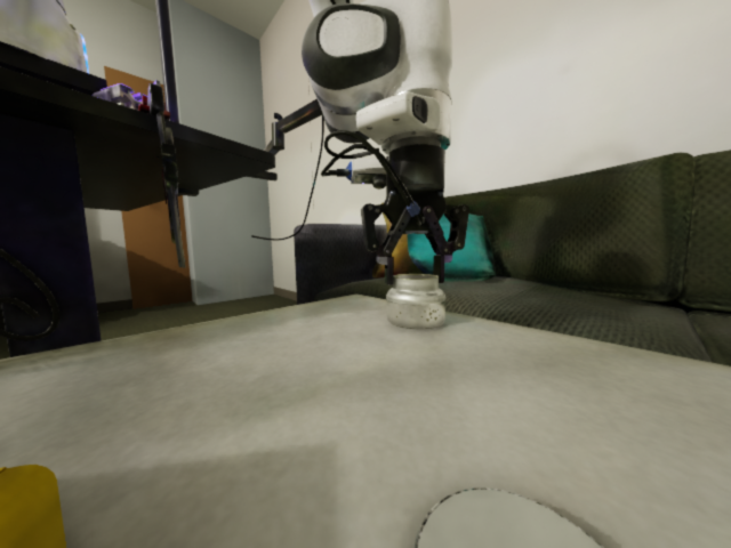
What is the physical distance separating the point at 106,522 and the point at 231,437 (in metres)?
0.051

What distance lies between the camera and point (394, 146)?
319 mm

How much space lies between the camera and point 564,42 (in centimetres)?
93.4

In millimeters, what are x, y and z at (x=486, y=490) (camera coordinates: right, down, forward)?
(46, 82, 97)

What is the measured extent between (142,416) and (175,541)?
0.335 ft

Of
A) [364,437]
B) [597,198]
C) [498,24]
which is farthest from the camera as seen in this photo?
[498,24]

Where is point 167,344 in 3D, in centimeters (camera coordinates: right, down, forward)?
(-22.1, 7.8, 28.7)

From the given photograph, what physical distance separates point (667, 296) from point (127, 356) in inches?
40.79

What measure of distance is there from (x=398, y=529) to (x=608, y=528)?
0.077 m

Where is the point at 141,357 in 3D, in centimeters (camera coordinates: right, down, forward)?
(-22.0, 8.2, 25.2)

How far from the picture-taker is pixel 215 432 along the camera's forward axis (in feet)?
0.487

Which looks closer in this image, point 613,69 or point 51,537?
point 51,537

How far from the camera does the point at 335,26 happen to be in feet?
0.895

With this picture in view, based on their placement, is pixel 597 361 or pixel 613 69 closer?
pixel 597 361

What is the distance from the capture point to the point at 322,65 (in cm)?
28.2

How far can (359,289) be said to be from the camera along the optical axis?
756 mm

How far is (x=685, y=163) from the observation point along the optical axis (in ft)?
2.028

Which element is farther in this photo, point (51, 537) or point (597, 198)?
point (597, 198)

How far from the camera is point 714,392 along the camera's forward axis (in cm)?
17.8

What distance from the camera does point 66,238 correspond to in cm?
35.5

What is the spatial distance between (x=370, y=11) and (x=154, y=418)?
40.3 cm

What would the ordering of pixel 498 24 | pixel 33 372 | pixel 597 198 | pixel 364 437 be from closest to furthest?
pixel 364 437
pixel 33 372
pixel 597 198
pixel 498 24

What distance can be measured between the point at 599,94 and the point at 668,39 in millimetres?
173
